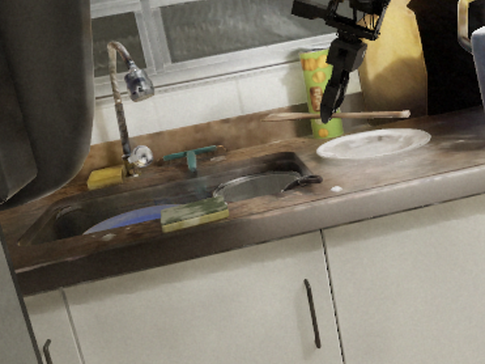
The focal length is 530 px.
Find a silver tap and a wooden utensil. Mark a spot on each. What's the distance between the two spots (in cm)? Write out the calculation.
Silver tap: at (130, 170), depth ≈ 124.1 cm
Wooden utensil: at (335, 114), depth ≈ 107.6 cm
Offset across the image ≈ 47.8 cm
Depth offset = 124.1 - 107.6 = 16.5 cm
Total distance = √(offset across the image² + depth offset²) = √(47.8² + 16.5²) = 50.6 cm
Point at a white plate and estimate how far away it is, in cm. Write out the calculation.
Pixel: (396, 142)
Edges: (316, 152), (429, 138)
Apparent size = √((429 - 316)² + (152 - 138)²) = 114 px
Real size ≈ 22.1 cm
Depth = focal length × real size / apparent size = 530 × 22.1 / 114 = 102.7 cm
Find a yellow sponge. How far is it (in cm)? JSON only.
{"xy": [118, 172], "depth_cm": 121.7}
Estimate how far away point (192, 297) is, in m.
0.84
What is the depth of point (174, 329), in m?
0.85
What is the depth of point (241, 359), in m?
0.87
